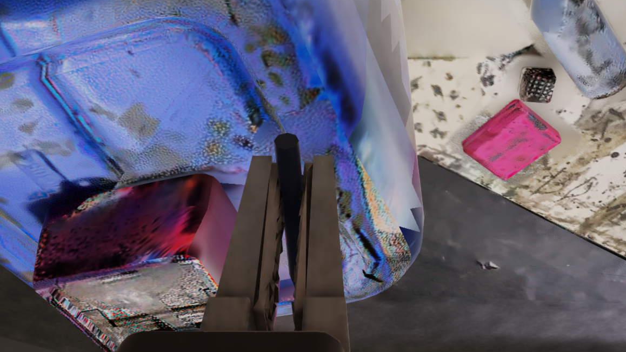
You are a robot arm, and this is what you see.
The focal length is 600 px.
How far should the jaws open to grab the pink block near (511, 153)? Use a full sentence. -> The pink block near (511, 153) is roughly 9.4 cm across.
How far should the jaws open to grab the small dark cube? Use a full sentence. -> The small dark cube is roughly 3.8 cm across.
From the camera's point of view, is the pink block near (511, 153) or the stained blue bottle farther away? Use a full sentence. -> For the stained blue bottle versus the pink block near (511, 153), the deeper object is the pink block.
